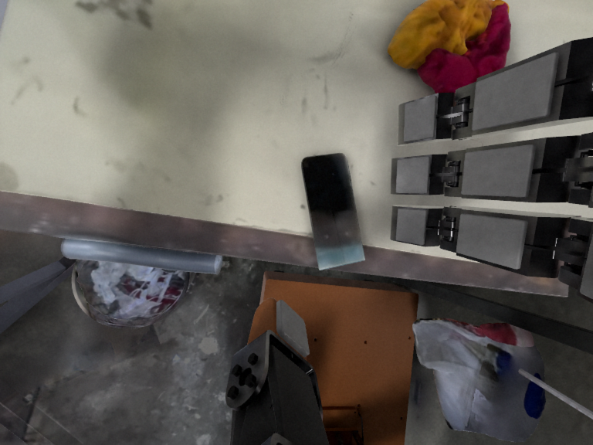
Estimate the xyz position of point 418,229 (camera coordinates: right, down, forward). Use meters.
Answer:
(0.091, 0.005, 0.164)

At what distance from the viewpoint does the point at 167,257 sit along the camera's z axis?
201 mm

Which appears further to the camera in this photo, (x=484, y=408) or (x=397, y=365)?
(x=397, y=365)

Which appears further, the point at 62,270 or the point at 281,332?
the point at 62,270

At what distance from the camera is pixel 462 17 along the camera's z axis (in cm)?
21.1

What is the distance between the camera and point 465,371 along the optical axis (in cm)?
64.8

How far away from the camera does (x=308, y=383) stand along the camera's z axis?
9.7 centimetres

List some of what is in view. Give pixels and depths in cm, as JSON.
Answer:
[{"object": "white plastic bag", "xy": [480, 365], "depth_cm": 62.3}, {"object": "blue-grey cylindrical bar", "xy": [152, 258], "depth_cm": 19.9}, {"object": "yellow cloth", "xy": [448, 32], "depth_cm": 21.0}]

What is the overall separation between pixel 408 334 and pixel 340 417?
0.369m

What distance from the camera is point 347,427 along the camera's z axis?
751mm

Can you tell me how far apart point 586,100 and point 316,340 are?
2.646ft

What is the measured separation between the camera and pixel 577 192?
0.101 m

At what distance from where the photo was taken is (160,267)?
0.205 m

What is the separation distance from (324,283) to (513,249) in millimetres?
705

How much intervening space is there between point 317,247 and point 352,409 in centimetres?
85.3

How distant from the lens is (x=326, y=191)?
0.661ft

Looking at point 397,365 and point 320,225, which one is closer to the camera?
point 320,225

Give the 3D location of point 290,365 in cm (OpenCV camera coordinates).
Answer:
(-0.2, 6.2, 9.5)
